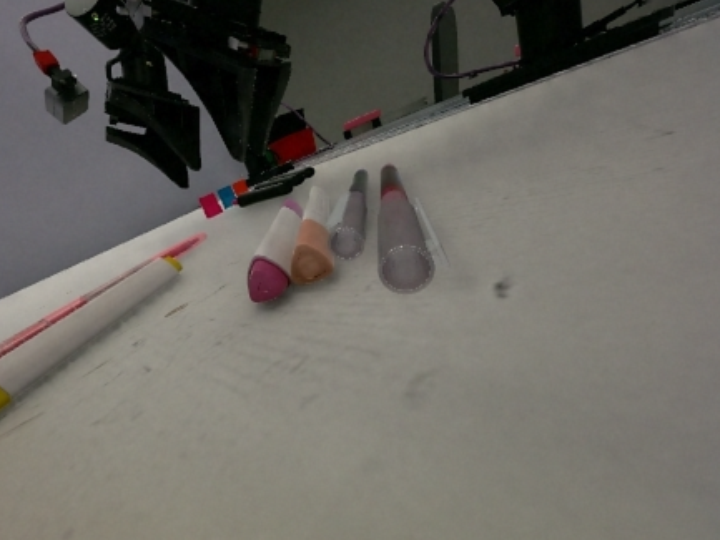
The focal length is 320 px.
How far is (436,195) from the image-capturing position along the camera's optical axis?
136 millimetres

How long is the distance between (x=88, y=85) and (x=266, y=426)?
1.087 meters

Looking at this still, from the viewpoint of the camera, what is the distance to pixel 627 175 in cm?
9.4

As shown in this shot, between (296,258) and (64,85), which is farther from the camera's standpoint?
(64,85)

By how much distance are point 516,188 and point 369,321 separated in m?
0.074

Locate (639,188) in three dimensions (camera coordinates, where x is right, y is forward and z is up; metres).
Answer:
(0.060, 0.085, 0.018)

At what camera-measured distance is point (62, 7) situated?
1.178 feet

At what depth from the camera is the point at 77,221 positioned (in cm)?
67.7

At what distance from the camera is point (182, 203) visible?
905 millimetres

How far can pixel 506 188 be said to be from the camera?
115 millimetres

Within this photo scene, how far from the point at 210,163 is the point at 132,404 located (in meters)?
1.109

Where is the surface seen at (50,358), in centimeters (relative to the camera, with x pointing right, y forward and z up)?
(-10.8, 9.0, -3.1)

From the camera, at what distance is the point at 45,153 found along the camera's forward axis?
24.82 inches

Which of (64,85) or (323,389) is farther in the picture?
(64,85)

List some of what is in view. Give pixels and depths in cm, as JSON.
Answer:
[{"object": "thin pen", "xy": [93, 319], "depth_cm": 10.8}, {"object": "peach pen cap", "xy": [318, 261], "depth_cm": 8.9}, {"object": "black highlighter pen", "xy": [283, 190], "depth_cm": 32.7}]

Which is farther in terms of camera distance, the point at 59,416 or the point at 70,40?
the point at 70,40

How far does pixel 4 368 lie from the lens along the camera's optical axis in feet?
0.261

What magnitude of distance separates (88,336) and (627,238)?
6.26 inches
